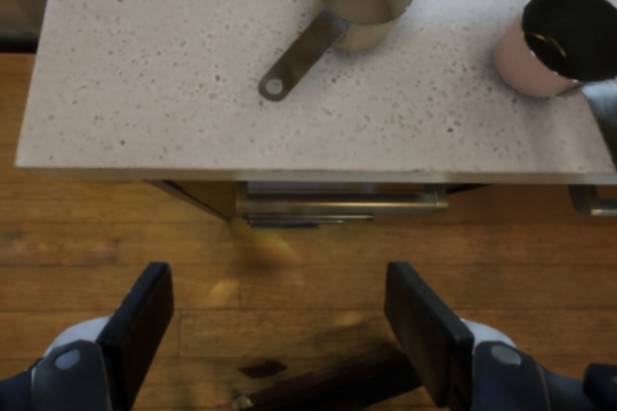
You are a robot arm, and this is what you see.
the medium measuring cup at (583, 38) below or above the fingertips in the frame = Above
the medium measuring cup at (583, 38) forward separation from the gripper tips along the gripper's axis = 9.4 cm
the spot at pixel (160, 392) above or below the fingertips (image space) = Below
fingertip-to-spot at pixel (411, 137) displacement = Right by 8.2 cm, up by 4.0 cm, forward by 7.8 cm
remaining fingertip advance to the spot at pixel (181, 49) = 10.0 cm
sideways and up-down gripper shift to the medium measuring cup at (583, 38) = Right by 18.7 cm, up by 9.8 cm
